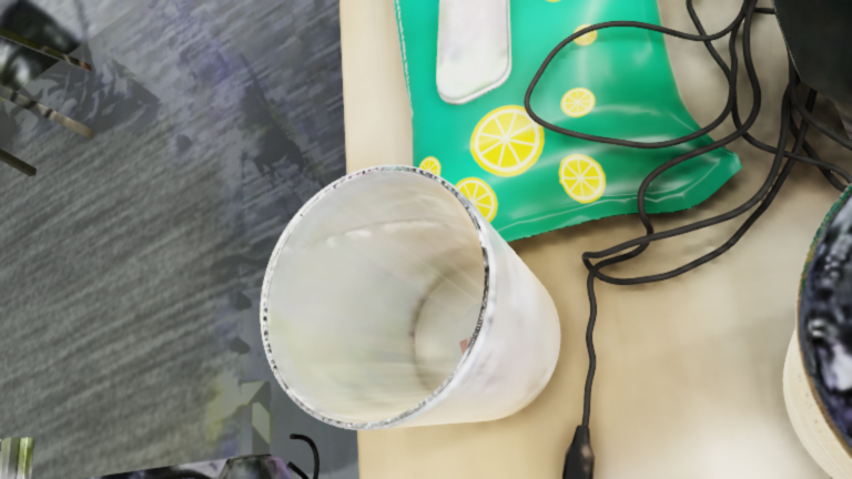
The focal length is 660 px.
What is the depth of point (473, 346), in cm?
20.8
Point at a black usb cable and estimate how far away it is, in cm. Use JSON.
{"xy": [572, 468], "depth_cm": 29.5}
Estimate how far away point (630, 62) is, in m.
0.321
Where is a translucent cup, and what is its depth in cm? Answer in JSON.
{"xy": [383, 230], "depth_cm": 28.3}
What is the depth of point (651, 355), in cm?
30.3
